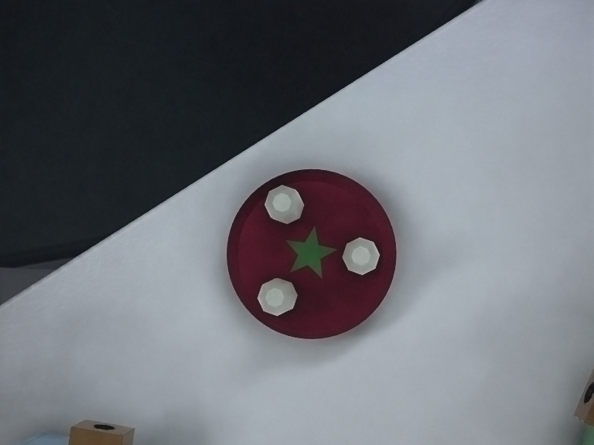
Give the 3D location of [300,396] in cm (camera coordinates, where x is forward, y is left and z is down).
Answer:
(39.0, -0.2, 7.9)

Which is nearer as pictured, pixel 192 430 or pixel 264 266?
pixel 264 266

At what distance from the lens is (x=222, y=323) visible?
15.57 inches

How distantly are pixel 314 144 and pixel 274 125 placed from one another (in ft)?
1.570

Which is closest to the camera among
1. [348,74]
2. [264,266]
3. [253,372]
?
[264,266]

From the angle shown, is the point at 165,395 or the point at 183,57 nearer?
the point at 165,395

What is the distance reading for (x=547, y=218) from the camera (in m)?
0.386

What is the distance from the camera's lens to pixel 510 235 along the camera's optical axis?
387 millimetres

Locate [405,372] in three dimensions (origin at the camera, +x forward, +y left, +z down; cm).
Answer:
(38.7, -4.9, 6.8)

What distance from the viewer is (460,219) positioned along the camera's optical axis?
0.389m

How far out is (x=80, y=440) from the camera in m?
0.348

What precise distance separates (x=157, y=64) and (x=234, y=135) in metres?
0.110

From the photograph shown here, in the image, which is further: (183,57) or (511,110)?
(183,57)

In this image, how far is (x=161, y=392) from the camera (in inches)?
15.58

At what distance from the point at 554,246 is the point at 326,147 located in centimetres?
11.3

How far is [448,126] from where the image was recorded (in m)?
0.392

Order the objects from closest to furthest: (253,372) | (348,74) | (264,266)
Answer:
(264,266) → (253,372) → (348,74)

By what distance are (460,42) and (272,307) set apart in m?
0.153

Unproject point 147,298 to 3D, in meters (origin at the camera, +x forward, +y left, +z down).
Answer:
(0.399, 0.070, 0.035)

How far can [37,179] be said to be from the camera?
2.912 feet

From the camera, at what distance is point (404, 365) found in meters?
0.387

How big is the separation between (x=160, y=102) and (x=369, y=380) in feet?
1.830

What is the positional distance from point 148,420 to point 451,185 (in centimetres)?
17.6
